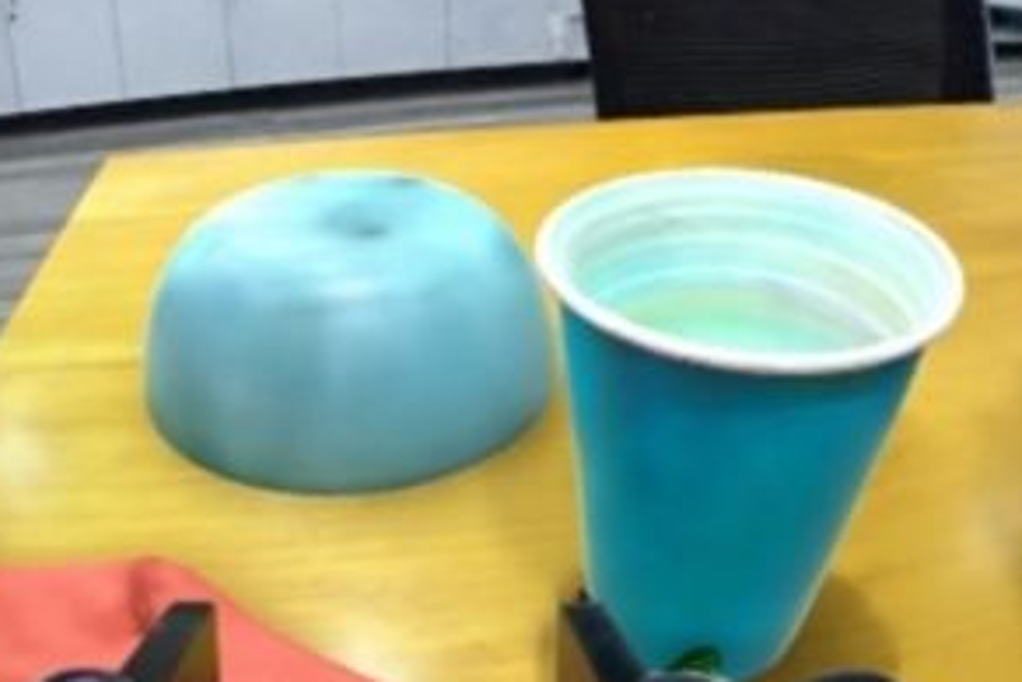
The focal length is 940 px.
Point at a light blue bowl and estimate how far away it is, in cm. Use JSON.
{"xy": [274, 368], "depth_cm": 30.0}
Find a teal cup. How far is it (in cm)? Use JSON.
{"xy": [733, 519], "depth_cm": 18.3}
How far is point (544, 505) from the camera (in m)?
0.294
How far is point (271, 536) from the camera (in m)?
0.285
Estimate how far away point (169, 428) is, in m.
0.327
